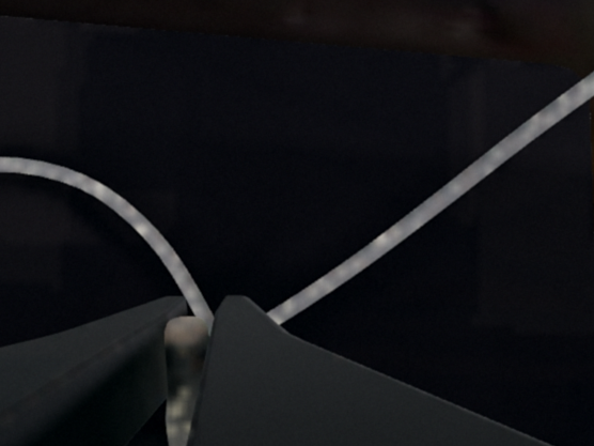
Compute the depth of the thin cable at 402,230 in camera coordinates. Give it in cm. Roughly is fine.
Looking through the camera, the thin cable at 402,230 is about 16 cm away.
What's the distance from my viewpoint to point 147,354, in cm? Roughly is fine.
Along the camera's viewing axis, point 147,354 is 7 cm out.
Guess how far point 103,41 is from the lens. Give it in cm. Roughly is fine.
Measured from the camera, point 103,41 is 21 cm away.
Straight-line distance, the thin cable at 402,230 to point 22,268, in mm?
From the thin cable at 402,230 to point 22,268 it is 94 mm.
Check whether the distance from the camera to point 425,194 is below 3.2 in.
No
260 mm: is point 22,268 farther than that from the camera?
No
